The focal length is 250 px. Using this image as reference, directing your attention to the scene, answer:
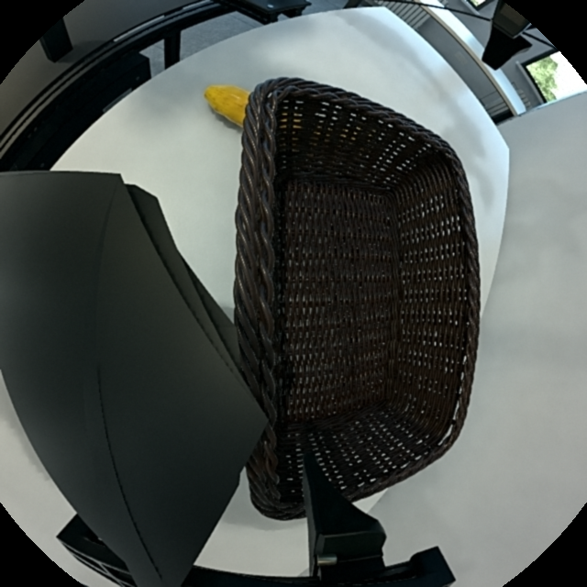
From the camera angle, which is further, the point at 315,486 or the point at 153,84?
the point at 153,84

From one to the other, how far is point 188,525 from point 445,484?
375 mm

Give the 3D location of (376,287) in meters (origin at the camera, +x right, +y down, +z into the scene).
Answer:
(0.081, -0.006, 0.233)

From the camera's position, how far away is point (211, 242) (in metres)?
0.188

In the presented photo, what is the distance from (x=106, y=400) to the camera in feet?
0.097

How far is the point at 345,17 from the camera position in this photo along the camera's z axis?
24.8 centimetres

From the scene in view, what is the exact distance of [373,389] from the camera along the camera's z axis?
9.26 inches

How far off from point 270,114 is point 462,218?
177 millimetres

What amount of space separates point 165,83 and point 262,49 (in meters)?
0.130

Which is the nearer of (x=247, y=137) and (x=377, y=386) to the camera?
(x=247, y=137)

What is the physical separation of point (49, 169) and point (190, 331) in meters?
0.675

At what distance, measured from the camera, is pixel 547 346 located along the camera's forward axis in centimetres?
21.7

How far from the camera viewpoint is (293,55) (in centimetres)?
21.2

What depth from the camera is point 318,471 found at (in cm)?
9.7

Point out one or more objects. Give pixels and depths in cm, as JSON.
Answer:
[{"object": "dark brown woven basket", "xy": [264, 253], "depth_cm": 11.1}]

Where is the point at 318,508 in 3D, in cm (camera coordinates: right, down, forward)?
(0.9, 8.1, 6.8)

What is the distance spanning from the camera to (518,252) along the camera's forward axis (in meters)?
0.343

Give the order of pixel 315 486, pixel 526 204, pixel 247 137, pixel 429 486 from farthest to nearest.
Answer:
pixel 526 204 > pixel 429 486 > pixel 247 137 > pixel 315 486
